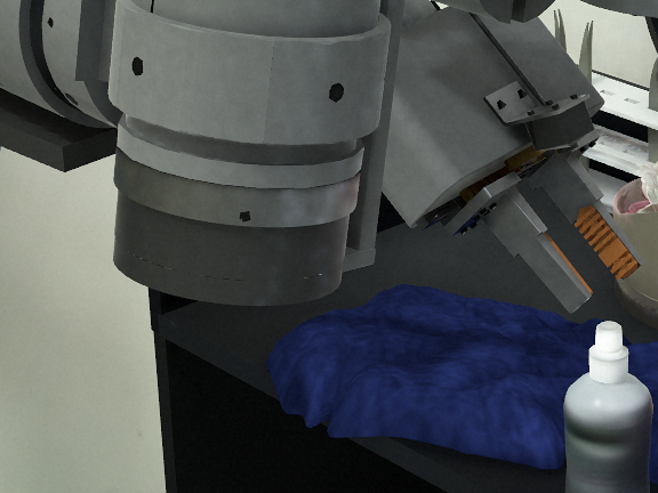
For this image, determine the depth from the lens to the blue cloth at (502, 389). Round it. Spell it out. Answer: fifty-one inches
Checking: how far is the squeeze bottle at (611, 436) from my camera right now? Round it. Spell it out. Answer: forty-seven inches
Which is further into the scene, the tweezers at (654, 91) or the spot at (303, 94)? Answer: the tweezers at (654, 91)
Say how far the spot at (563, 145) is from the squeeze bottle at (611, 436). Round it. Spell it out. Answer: six inches
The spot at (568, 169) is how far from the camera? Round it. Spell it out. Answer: forty-eight inches
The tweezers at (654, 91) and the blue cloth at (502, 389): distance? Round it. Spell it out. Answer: thirteen inches
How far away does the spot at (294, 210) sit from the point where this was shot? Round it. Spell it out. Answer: thirty-two inches
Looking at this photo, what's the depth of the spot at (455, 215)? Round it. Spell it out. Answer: forty-six inches
